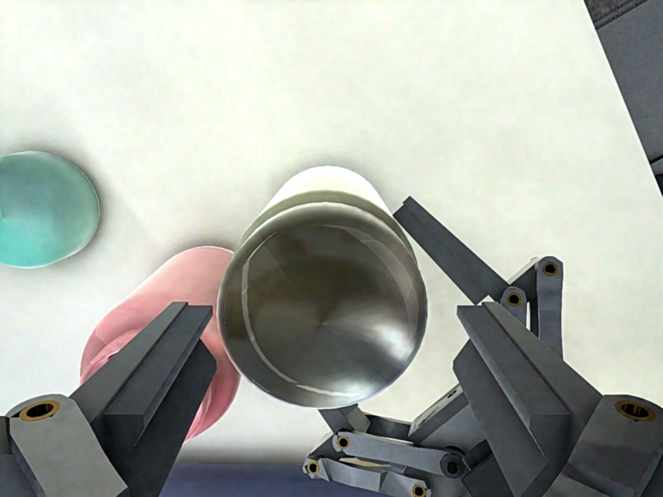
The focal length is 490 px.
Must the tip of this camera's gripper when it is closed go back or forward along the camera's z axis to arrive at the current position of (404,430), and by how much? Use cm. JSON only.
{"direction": "forward", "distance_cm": 8.7}

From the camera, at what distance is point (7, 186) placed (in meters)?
0.28

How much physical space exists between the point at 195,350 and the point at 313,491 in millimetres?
250

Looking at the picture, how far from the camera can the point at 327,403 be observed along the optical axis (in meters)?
0.16

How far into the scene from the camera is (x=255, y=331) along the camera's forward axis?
15.5 cm

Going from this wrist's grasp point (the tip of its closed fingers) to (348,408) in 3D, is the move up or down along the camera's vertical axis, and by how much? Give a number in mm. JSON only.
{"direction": "down", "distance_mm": 51}

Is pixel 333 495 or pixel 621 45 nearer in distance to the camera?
pixel 333 495

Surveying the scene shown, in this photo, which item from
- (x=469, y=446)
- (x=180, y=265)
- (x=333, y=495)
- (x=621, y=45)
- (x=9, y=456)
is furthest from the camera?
(x=621, y=45)

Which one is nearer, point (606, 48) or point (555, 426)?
point (555, 426)

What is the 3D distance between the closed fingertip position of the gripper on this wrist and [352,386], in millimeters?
22

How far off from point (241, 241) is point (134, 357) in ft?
0.25

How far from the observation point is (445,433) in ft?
0.71

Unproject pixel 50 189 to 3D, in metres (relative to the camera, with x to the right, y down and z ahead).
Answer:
(-0.161, -0.034, 0.279)

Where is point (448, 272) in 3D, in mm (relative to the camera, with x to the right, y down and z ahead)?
(53, 11, 219)

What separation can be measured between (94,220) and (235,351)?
0.660 feet

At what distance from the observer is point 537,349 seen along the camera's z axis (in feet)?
0.38

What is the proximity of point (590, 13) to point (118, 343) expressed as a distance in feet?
3.79

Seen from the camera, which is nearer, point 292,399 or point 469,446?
point 292,399

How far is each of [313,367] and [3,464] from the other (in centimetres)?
9.2

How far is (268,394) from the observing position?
165 millimetres

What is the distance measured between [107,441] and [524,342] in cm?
9.4

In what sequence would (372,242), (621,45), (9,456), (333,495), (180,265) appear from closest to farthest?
(9,456) → (372,242) → (180,265) → (333,495) → (621,45)

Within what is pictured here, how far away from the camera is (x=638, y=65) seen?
64.8cm

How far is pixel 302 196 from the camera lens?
17.7 centimetres

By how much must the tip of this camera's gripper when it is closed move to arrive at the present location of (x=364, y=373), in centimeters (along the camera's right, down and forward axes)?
(1.0, 1.6, 0.1)

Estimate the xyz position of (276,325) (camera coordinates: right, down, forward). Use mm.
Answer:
(-18, 24, 154)

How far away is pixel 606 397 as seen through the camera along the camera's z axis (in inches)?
3.40
